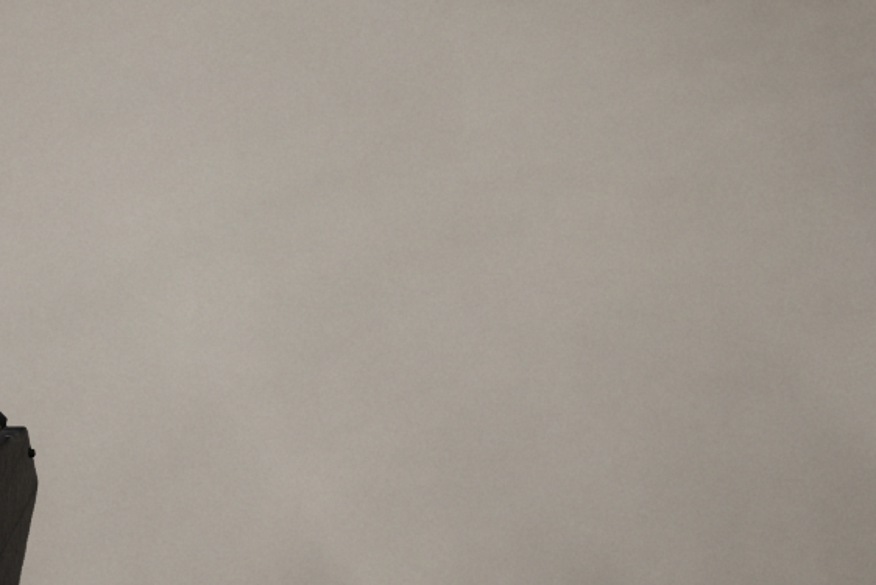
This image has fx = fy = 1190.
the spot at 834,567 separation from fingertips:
6 cm
